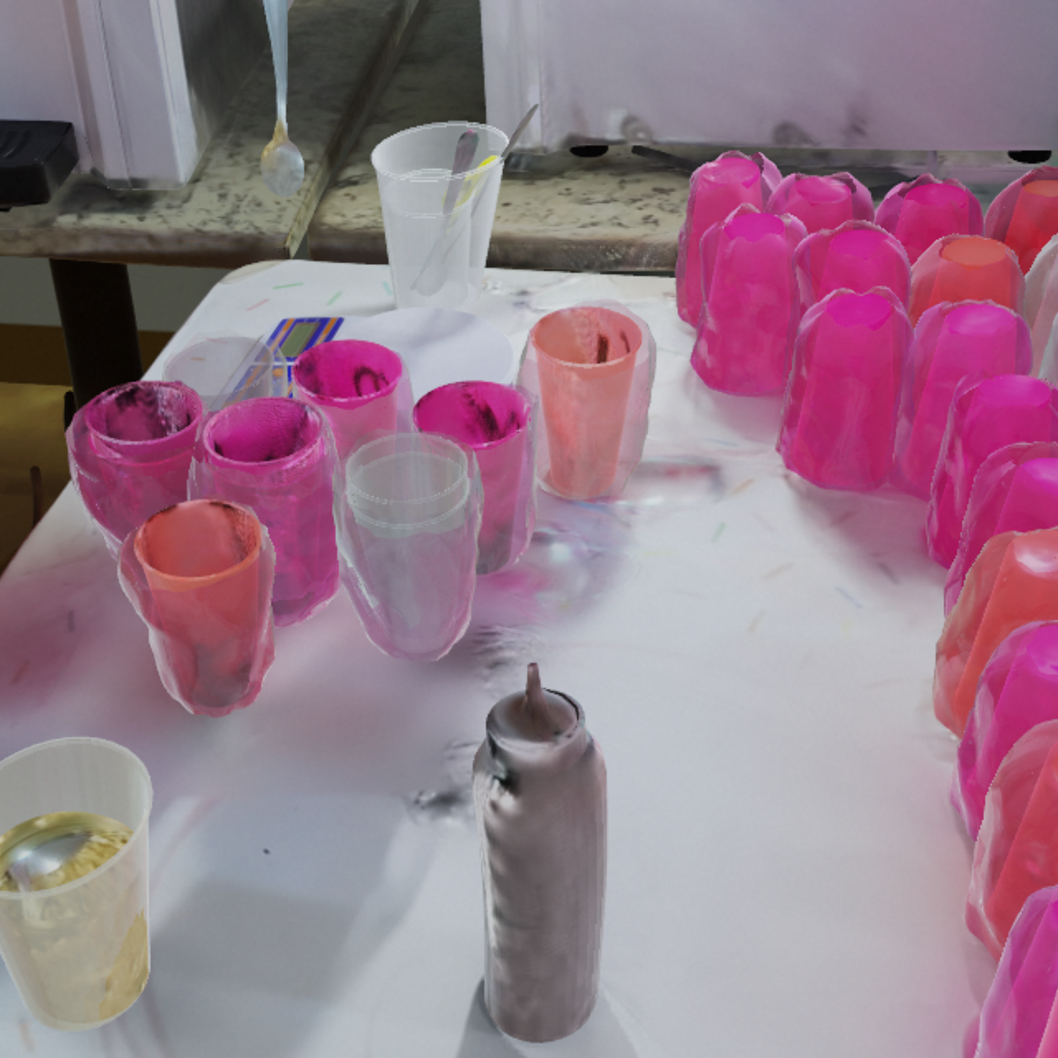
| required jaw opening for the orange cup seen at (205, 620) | 81 mm |
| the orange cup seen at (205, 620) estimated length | 129 mm |
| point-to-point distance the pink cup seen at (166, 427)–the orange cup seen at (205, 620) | 192 mm |
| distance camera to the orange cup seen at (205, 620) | 1019 mm |
